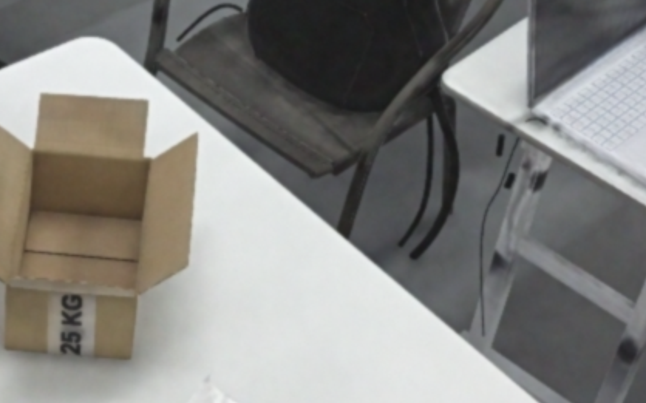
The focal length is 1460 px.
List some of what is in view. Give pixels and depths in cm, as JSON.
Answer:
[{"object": "brown cardboard box", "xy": [71, 190], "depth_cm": 169.8}]

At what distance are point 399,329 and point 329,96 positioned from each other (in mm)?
886

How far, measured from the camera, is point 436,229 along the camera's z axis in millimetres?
2809

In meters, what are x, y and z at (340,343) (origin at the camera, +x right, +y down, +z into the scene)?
(0.020, 0.161, 1.650)

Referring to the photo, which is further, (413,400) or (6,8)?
(6,8)

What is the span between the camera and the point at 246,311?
1.663 meters

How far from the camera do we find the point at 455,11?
8.583 feet

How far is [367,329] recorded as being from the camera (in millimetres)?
1672

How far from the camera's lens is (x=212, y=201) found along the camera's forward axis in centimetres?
178.7

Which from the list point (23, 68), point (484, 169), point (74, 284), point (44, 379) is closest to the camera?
point (74, 284)

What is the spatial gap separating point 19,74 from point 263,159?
1177 millimetres

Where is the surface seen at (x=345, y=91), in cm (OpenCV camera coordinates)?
(3.8, -18.7, 248.4)

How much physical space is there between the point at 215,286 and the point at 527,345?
1211 mm

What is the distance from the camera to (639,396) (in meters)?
2.713

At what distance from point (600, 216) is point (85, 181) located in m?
1.614

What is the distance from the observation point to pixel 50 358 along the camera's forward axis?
1.566 meters

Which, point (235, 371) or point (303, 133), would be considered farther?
point (303, 133)

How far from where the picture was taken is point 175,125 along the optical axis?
187.9 cm
